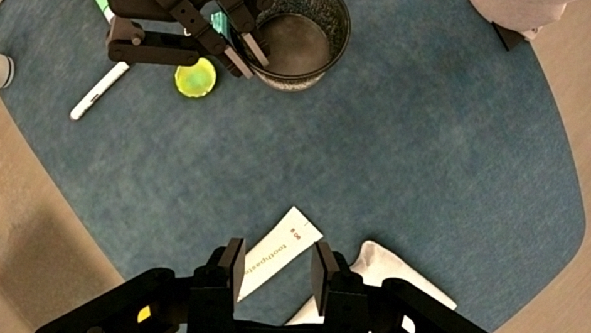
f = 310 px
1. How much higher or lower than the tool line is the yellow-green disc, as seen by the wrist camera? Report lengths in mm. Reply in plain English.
Jog 137 mm up.
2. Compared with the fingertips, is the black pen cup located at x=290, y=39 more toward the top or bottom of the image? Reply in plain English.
The black pen cup located at x=290, y=39 is closer to the top edge than the fingertips.
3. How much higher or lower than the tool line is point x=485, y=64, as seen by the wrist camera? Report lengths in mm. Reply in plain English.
Jog 169 mm up.
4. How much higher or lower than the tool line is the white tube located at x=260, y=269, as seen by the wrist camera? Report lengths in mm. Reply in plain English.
Jog 107 mm down.
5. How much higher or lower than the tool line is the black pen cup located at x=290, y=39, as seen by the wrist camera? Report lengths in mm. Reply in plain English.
Jog 158 mm up.
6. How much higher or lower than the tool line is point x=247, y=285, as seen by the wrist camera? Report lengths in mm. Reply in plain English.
Jog 129 mm down.
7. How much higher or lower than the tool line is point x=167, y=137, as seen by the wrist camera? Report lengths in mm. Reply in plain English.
Jog 57 mm up.
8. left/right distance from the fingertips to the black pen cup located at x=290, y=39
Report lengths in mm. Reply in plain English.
Just about 10 mm to the right.
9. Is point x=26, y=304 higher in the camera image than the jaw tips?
No.
